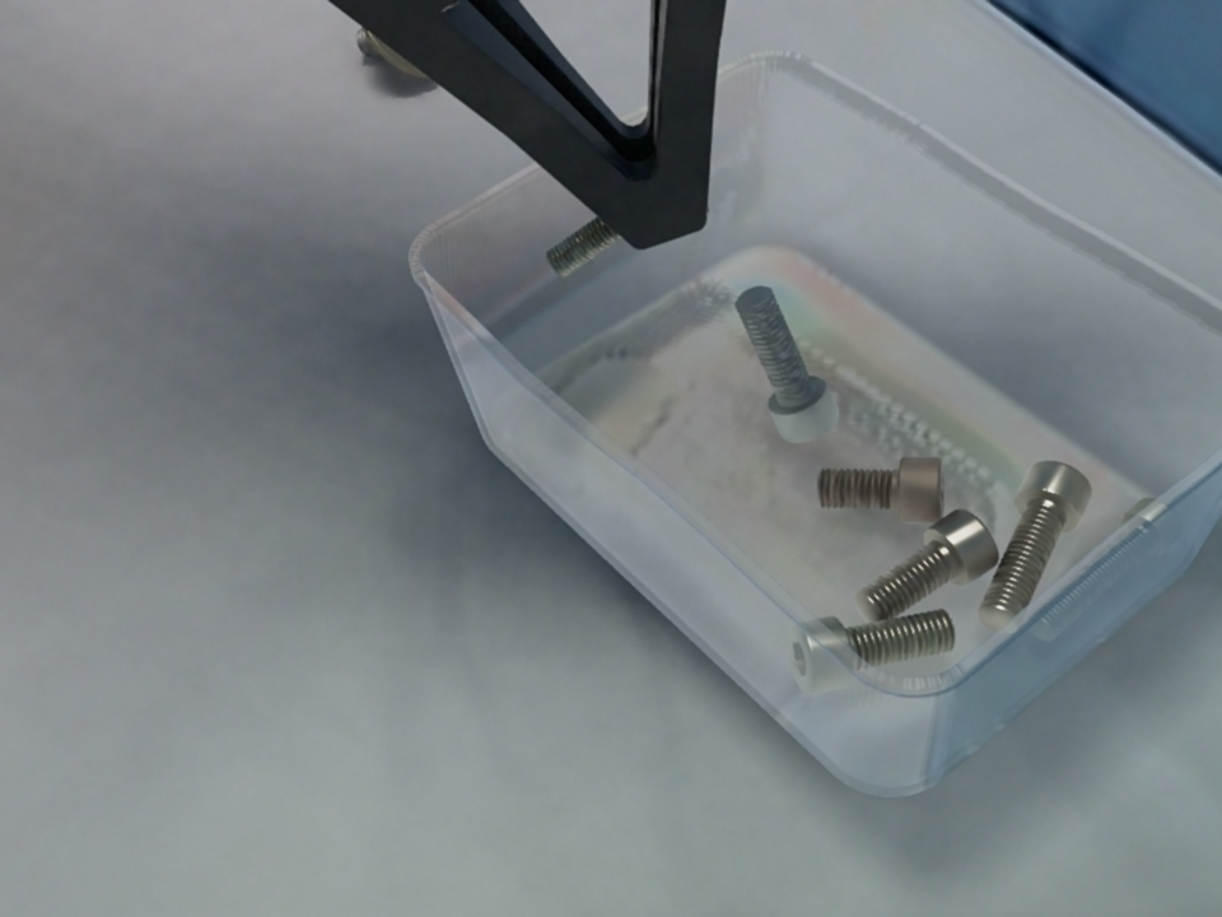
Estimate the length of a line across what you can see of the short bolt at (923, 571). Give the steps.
Physical size ≈ 2.8 cm
Opposite edges: (860, 614), (987, 529)
Size in the image = √((987 − 860)² + (614 − 529)²) = 153 px
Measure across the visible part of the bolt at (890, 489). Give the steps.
Physical size ≈ 2.5 cm
Opposite edges: (817, 489), (944, 489)
Size in the image = 944 − 817 = 127 px
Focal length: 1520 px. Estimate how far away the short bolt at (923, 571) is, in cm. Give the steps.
Depth = focal length × physical size / size in the image = 1520 × 2.8 / 153 = 27.8 cm
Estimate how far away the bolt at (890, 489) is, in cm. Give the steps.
Depth = focal length × physical size / size in the image = 1520 × 2.5 / 127 = 29.9 cm
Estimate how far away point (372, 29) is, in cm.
23.4
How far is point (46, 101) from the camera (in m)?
0.416
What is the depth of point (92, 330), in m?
0.353
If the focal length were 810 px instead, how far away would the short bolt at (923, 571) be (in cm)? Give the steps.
Depth = focal length × physical size / size in the image = 810 × 2.8 / 153 = 14.8 cm
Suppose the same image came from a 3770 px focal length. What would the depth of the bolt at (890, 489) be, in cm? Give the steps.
Depth = focal length × physical size / size in the image = 3770 × 2.5 / 127 = 74.2 cm
